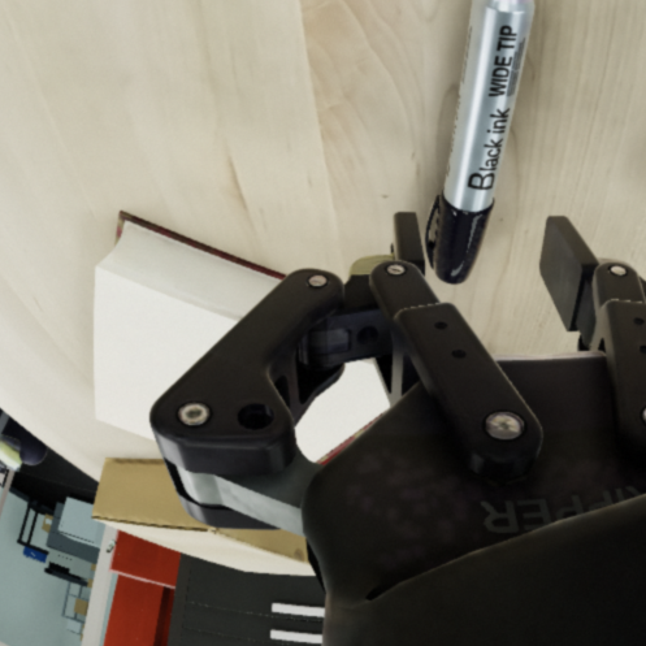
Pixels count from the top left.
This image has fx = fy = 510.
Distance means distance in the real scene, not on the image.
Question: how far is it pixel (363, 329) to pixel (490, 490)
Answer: About 0.058 m apart.

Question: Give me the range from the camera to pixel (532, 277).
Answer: Close to 0.258 m.

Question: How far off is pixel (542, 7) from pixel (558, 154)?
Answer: It's about 0.068 m.

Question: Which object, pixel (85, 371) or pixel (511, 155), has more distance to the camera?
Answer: Probably pixel (85, 371).

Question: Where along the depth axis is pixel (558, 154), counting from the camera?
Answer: Looks like 0.191 m.

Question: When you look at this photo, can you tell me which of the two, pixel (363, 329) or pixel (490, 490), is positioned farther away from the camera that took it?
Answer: Pixel (363, 329) is the farther one.

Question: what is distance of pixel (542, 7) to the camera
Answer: It's about 0.140 m away.

